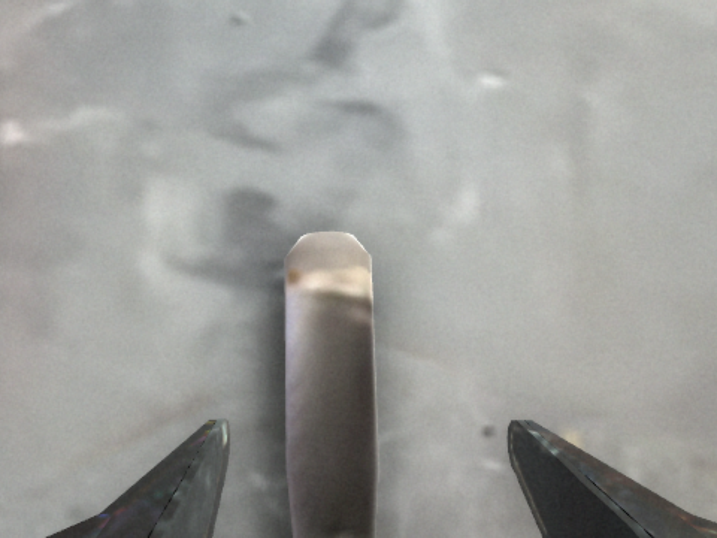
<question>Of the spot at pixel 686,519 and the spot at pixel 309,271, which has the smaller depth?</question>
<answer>The spot at pixel 686,519.</answer>
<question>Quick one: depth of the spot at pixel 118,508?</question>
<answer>5.0 cm.</answer>
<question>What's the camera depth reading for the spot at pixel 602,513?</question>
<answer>5.5 cm.</answer>
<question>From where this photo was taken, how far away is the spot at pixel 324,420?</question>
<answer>7.9 cm.</answer>
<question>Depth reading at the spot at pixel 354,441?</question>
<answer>7.9 cm.</answer>
